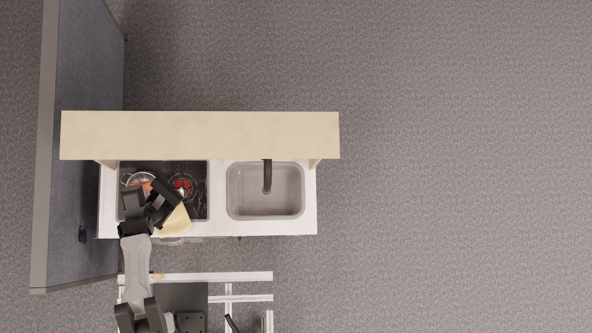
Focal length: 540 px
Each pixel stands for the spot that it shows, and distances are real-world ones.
pixel <24, 123>–pixel <340, 243> distance ... 1.42 metres.
range to pixel <152, 263> ... 2.24 metres.
depth at pixel <24, 123> ... 2.28 metres.
distance camera to pixel <340, 243> ... 2.33 metres.
estimated depth of pixel <360, 63> ... 2.46 metres.
lens-to-pixel <2, 122> distance ... 2.27 metres.
dist pixel <2, 122> to pixel <152, 263> ... 0.87 metres.
